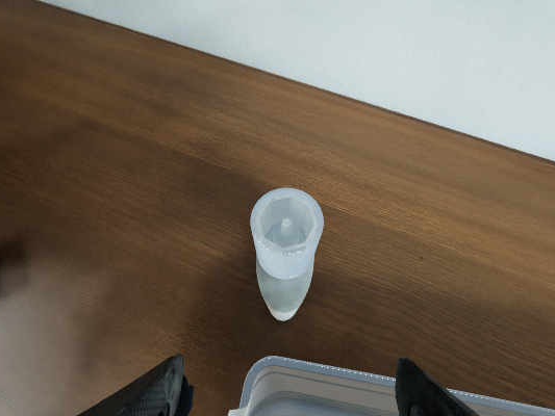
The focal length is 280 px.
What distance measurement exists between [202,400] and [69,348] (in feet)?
0.368

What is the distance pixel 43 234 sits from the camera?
0.864 ft

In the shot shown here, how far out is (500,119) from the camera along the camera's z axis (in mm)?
276

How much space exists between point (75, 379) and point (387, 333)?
0.791 ft

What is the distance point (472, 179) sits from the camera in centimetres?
28.2

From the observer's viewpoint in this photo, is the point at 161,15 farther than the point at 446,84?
Yes

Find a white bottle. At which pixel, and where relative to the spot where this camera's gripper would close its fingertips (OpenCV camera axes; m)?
(279, 294), offset (-0.002, -0.008, 0.054)

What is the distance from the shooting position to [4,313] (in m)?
0.235

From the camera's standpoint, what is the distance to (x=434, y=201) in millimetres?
272

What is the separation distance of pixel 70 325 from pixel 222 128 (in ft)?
0.740

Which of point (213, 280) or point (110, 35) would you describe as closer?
point (213, 280)

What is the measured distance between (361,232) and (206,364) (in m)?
0.171

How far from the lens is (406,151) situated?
0.298 m

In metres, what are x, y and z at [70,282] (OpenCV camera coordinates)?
(-0.175, 0.063, 0.245)

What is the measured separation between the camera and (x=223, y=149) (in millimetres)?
301

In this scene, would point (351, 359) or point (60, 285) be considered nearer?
point (351, 359)

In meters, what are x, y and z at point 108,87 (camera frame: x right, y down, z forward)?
(-0.199, -0.143, 0.340)

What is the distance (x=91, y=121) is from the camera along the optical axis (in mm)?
319
